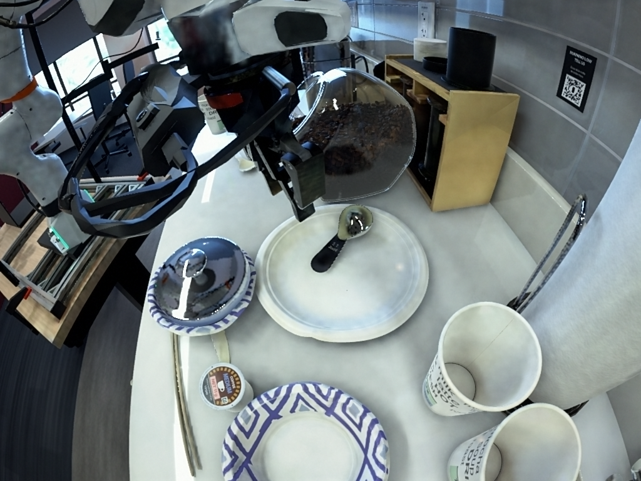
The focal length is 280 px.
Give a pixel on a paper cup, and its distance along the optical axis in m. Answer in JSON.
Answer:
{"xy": [506, 346], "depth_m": 0.200}

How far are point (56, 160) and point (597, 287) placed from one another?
888 mm

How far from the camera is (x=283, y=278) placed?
0.371 m

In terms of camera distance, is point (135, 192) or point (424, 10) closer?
point (135, 192)

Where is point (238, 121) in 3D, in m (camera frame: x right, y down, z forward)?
(-0.063, -0.091, 0.198)

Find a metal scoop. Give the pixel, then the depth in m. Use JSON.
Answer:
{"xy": [351, 217], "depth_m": 0.420}

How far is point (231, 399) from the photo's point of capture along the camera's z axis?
227 mm

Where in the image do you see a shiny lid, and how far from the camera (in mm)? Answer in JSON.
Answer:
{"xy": [212, 279], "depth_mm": 317}

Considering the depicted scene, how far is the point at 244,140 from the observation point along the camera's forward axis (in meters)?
0.115

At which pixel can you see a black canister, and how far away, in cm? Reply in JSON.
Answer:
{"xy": [478, 54], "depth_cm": 27.0}

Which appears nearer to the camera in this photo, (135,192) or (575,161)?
(135,192)

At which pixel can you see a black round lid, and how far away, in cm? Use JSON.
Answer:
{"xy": [441, 67], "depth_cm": 36.1}

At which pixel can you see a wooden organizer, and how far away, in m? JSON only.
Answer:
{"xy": [488, 115], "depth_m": 0.313}

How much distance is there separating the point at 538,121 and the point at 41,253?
1.307 metres

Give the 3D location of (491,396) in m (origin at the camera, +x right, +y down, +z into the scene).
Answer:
(0.157, 0.143, 0.200)

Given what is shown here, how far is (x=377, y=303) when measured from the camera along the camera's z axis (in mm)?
333

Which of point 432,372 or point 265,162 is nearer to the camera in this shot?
point 432,372

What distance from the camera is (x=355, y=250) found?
1.291ft

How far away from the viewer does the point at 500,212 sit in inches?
16.32

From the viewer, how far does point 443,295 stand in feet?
1.088

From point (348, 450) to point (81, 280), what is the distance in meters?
0.699

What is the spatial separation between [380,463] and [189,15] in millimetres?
355

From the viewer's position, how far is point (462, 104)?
0.985 feet
